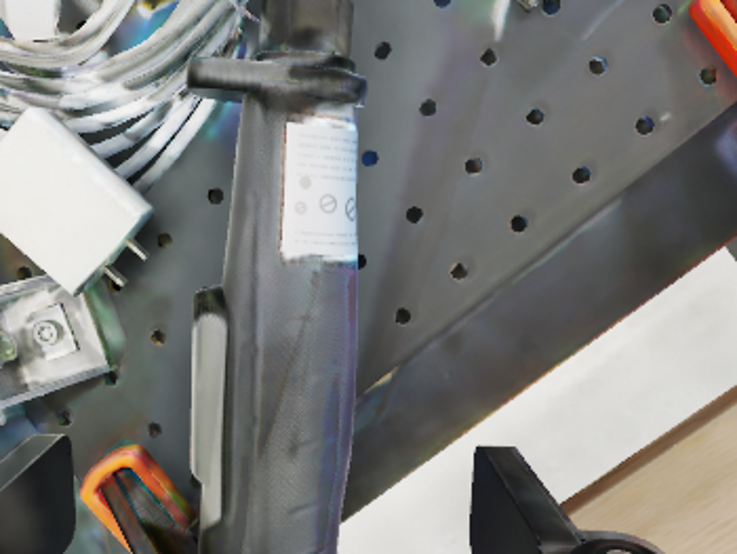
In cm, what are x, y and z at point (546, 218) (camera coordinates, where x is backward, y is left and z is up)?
(-22.7, -6.0, 1.9)

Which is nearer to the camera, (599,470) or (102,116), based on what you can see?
(102,116)

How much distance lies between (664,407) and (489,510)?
1.026 m

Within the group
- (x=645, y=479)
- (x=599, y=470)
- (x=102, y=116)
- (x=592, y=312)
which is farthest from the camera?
(x=599, y=470)

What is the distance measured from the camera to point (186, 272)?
233mm

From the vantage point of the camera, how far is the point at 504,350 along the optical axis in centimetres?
24.2

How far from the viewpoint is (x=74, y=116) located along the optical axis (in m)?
0.226

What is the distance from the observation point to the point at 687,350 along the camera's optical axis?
3.337 ft

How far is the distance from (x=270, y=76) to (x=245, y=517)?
0.424 feet

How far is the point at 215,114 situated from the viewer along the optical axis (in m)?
0.231

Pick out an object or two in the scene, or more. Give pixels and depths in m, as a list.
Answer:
- white charger (74, 247): 0.204 m

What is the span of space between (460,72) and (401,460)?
14.1cm

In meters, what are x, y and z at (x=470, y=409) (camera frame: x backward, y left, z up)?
(-0.243, -0.038, -0.051)

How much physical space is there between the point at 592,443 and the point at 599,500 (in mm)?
765

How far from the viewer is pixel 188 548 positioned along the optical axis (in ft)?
0.743

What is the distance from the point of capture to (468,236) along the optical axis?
229 mm

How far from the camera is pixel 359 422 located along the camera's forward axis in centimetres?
24.5

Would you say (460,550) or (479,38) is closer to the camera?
(479,38)
